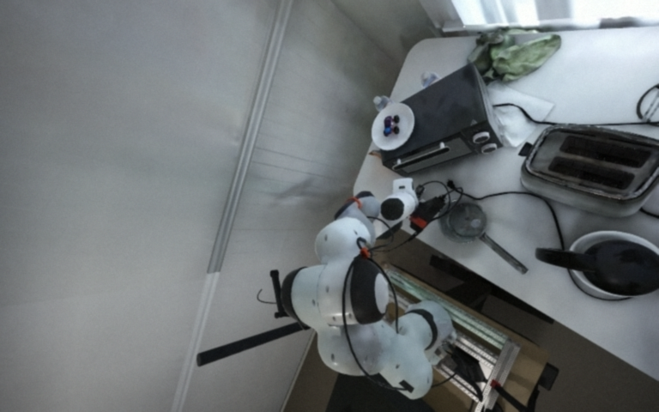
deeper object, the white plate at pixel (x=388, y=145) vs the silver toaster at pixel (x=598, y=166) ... the white plate
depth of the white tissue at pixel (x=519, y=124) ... 31.2 in
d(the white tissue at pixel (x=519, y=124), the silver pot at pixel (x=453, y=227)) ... 15.9 in
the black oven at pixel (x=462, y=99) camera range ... 29.0 in
